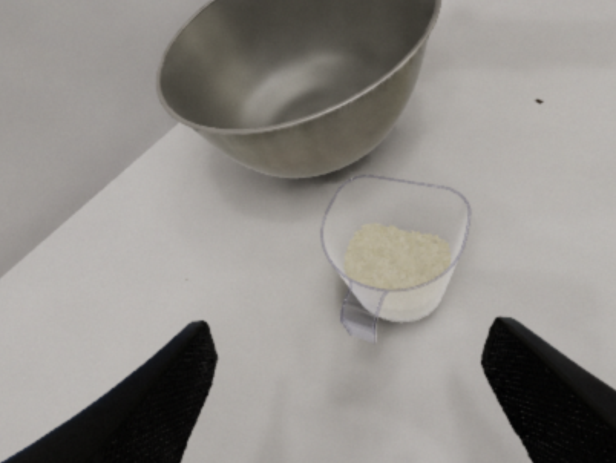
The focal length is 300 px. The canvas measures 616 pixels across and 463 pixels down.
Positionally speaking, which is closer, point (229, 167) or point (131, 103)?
point (229, 167)

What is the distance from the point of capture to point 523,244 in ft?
0.63

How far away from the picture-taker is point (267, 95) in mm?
347

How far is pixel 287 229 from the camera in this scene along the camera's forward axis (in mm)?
261

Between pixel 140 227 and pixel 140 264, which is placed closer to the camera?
pixel 140 264

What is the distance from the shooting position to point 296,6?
0.32 meters

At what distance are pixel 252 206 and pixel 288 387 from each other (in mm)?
162

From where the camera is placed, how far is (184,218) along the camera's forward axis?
306mm

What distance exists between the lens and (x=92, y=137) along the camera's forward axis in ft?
1.15

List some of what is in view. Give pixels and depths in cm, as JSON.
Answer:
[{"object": "silver metal container", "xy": [268, 85], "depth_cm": 34.9}, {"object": "clear container", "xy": [408, 215], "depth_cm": 17.3}]

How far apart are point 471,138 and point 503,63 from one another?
9.7 centimetres

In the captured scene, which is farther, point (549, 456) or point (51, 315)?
point (51, 315)

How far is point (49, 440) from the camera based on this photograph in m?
0.06

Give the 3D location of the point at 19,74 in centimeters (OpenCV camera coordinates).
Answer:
(-24.0, -12.7, 29.7)

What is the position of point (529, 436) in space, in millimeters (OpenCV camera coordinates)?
(67, 62, 77)

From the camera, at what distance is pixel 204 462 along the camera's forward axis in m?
0.18

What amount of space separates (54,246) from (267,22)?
31.9 cm

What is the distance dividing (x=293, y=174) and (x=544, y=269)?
18.9 cm
